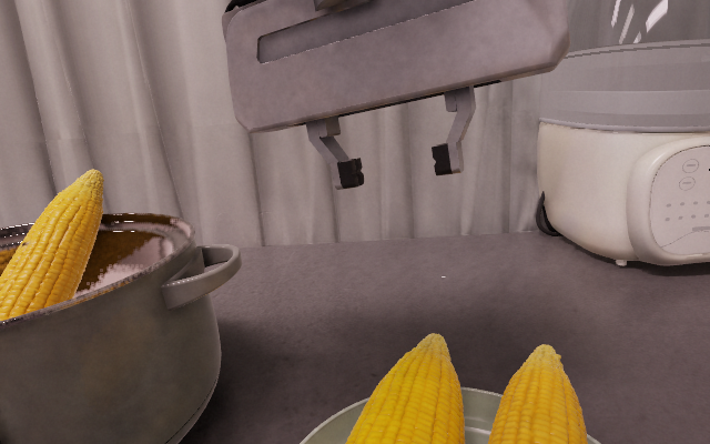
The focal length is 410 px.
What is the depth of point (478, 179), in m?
0.674
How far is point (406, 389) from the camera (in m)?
0.238
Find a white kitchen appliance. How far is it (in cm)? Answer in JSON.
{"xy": [639, 184], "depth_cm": 47.7}
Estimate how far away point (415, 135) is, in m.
0.656
